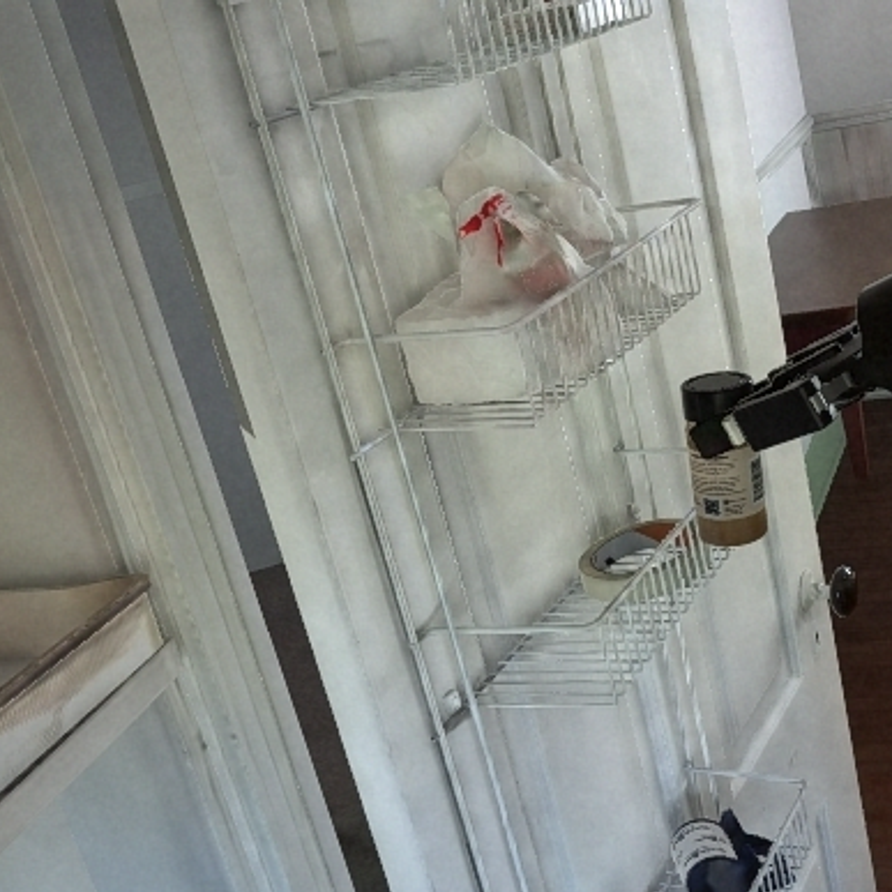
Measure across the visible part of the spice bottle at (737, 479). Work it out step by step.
True size ≈ 4.4 cm
Edge pixels: (691, 485), (762, 477)
Size in pixels = sqrt((762 - 691)^2 + (485 - 477)^2) = 71 px
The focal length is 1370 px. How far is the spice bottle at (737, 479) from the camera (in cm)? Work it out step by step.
Distance from the camera = focal length * true size / size in pixels = 1370 * 4.4 / 71 = 84.9 cm
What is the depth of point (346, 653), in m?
0.817
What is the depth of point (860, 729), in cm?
269.2
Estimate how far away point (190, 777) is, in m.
0.762
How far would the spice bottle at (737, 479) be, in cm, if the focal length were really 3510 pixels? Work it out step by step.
Distance from the camera = focal length * true size / size in pixels = 3510 * 4.4 / 71 = 217.5 cm
